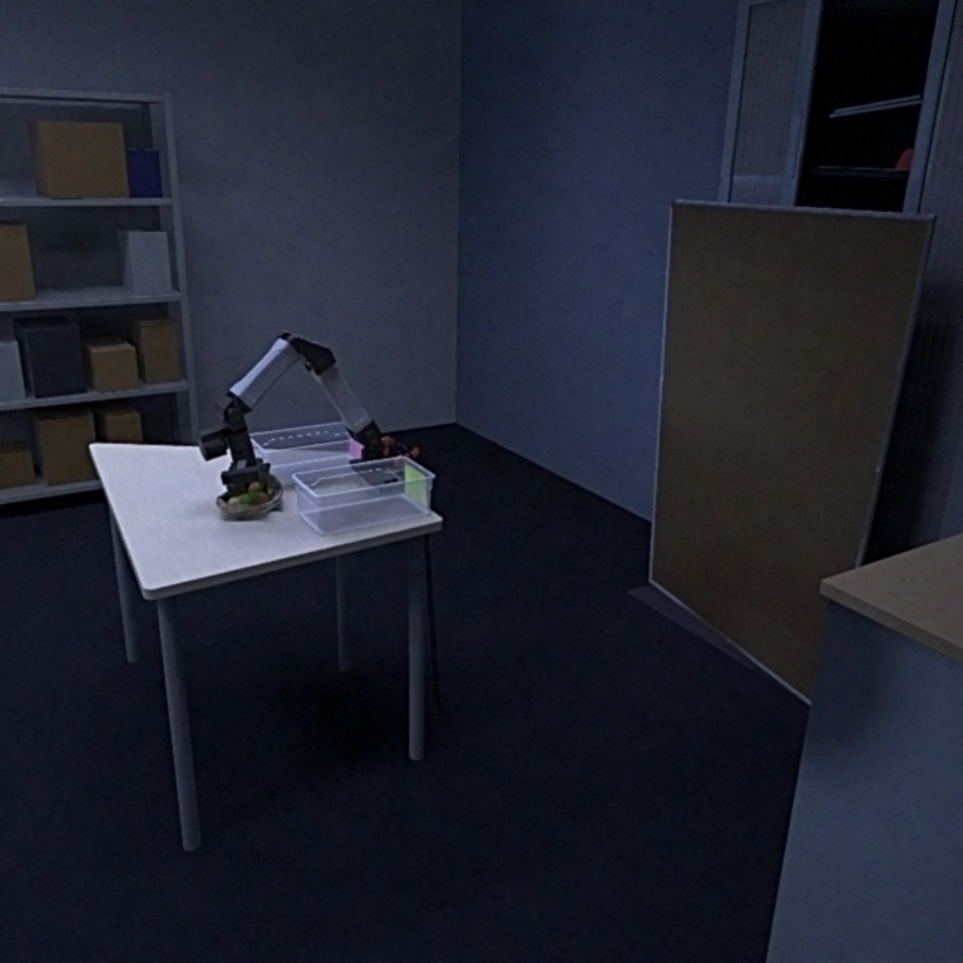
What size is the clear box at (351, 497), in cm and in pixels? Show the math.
Physical size ≈ 33.6 cm
Edge pixels: (298, 506), (432, 485)
Apparent size = √((432 − 298)² + (506 − 485)²) = 136 px
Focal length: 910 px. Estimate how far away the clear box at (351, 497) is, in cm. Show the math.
Distance = focal length × physical size / apparent size = 910 × 33.6 / 136 = 224.8 cm
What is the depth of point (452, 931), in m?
1.998
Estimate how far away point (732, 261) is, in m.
2.759
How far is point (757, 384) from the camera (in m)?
2.744
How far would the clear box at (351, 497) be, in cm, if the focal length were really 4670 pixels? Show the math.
Distance = focal length × physical size / apparent size = 4670 × 33.6 / 136 = 1153.8 cm
